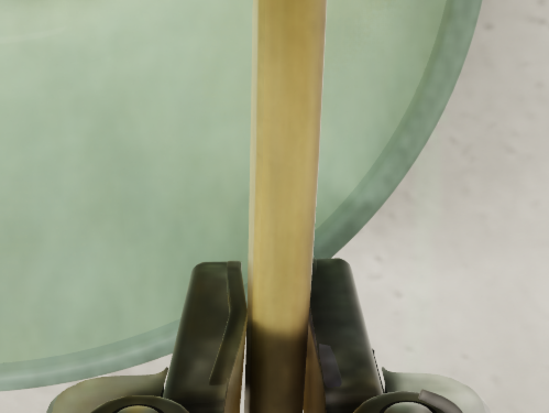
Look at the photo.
Input: What's the range from the camera to the spot at pixel (218, 268) (mm)? Leave out the unit.
Output: 162
Input: What's the range from the camera to the spot at pixel (442, 93) (mm)? Leave out the unit.
Output: 182
Input: What's the range from the camera to the spot at pixel (384, 239) (mm)? Leave out the unit.
Output: 314
Input: What's the range from the camera to the spot at pixel (379, 175) (mm)? Leave out the unit.
Output: 192
Input: What's the range from the camera to the spot at pixel (471, 161) (mm)? Leave out the unit.
Output: 300
Input: What's the range from the camera to the spot at pixel (349, 76) (mm)? Leave out the unit.
Output: 205
